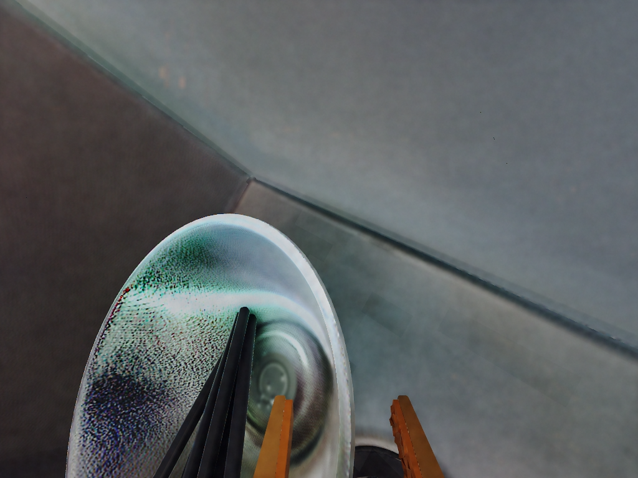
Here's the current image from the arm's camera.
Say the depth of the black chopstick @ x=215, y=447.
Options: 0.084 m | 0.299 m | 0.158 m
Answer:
0.158 m
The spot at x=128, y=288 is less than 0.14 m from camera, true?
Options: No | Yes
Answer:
No
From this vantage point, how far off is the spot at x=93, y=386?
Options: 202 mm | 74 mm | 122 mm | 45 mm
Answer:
202 mm
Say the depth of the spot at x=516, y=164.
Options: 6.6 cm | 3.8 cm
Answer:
6.6 cm
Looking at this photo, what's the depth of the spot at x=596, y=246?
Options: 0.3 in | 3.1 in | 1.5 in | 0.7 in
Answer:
3.1 in
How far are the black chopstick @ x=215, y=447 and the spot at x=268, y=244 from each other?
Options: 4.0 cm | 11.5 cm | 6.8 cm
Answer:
11.5 cm
